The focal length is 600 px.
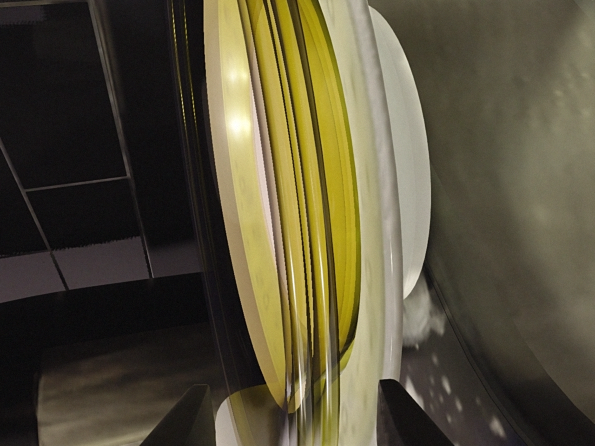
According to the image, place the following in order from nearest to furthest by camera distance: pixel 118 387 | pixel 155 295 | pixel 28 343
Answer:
1. pixel 118 387
2. pixel 28 343
3. pixel 155 295

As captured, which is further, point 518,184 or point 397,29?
point 397,29

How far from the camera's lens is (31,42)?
1.542 ft

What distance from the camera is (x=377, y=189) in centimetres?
11.7

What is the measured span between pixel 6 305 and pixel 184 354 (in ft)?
0.731

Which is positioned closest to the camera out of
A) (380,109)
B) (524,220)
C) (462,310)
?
(380,109)

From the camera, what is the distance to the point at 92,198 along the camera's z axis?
0.633 metres

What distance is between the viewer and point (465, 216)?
0.643ft

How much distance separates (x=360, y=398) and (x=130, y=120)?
1.454 ft

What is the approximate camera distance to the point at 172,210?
660mm

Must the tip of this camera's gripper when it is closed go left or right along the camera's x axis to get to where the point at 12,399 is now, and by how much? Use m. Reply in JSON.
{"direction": "left", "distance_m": 0.223}

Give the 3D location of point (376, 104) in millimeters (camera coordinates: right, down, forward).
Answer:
(15, -22, 113)

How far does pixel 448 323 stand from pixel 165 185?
1.603ft

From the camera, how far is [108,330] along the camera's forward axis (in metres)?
0.540

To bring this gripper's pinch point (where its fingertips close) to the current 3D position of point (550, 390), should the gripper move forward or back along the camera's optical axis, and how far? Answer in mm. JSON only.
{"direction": "forward", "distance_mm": 50}

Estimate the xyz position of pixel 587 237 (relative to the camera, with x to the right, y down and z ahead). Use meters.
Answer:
(0.094, 0.005, 0.192)

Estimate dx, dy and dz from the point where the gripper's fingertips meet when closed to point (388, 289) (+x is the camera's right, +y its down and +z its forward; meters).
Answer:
(0.019, -0.020, 0.014)

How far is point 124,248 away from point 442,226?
1.924 ft

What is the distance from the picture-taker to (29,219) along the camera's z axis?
2.083ft

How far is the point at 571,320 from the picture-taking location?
174mm

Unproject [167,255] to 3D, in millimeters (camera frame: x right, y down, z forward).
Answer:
(-158, 40, 728)

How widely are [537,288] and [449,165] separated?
53 millimetres

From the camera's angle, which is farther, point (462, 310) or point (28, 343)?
point (28, 343)

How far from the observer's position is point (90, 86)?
20.40 inches

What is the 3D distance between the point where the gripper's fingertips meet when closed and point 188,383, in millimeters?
404

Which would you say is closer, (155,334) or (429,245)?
(429,245)

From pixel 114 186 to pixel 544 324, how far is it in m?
0.530
